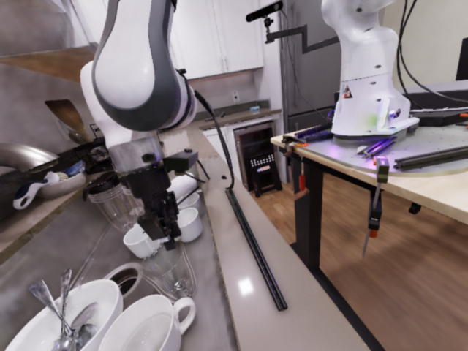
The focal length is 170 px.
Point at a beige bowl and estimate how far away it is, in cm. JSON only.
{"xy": [61, 190], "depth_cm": 53.0}
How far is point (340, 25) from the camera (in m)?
0.421
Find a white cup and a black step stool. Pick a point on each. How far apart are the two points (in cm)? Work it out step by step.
White cup: pixel (150, 325), depth ≈ 30.3 cm
Black step stool: pixel (260, 166), depth ≈ 190.8 cm
Offset across the image ≈ 58.9 cm
Depth offset = 190.8 − 30.3 = 160.5 cm
Total distance = √(offset across the image² + depth offset²) = √(58.9² + 160.5²) = 171.0 cm
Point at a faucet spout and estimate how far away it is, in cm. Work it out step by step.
Position in the image: (36, 161)
Edges: (26, 171), (30, 145)
Size in the image = √((30 − 26)² + (171 − 145)²) = 26 px
Real size ≈ 4.3 cm
Depth = focal length × real size / size in the image = 170 × 4.3 / 26 = 28.1 cm
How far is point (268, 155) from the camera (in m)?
1.901
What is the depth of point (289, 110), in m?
1.722
